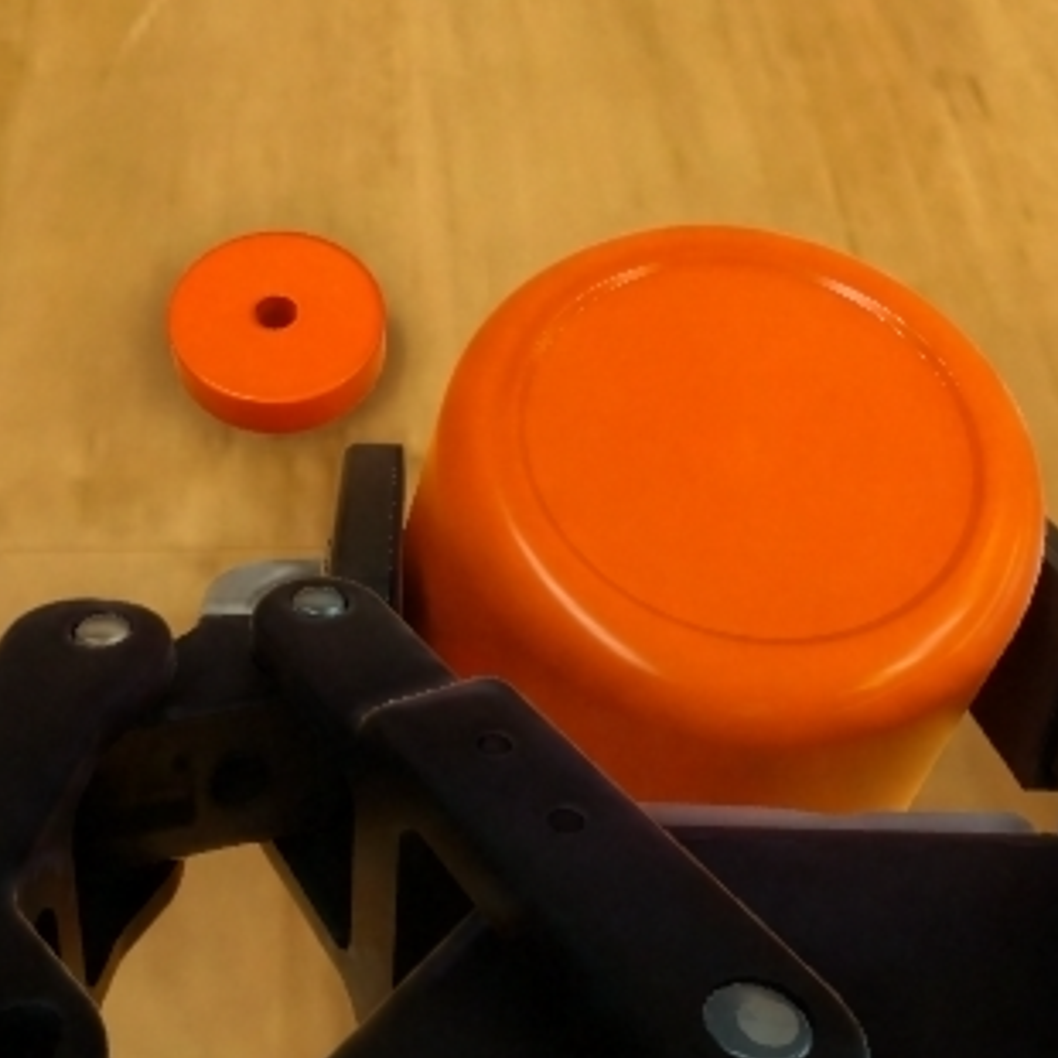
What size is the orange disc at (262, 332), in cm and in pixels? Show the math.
Actual size ≈ 3.6 cm
Endpoints: (167, 332), (384, 332)
Size in pixels = 384 − 167 = 217 px
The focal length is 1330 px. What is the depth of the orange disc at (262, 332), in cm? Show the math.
Distance = focal length × actual size / size in pixels = 1330 × 3.6 / 217 = 22.1 cm
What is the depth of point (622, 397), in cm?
12.5
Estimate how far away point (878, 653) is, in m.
0.11
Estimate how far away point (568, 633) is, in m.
0.11
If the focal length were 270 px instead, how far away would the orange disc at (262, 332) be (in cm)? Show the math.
Distance = focal length × actual size / size in pixels = 270 × 3.6 / 217 = 4.5 cm
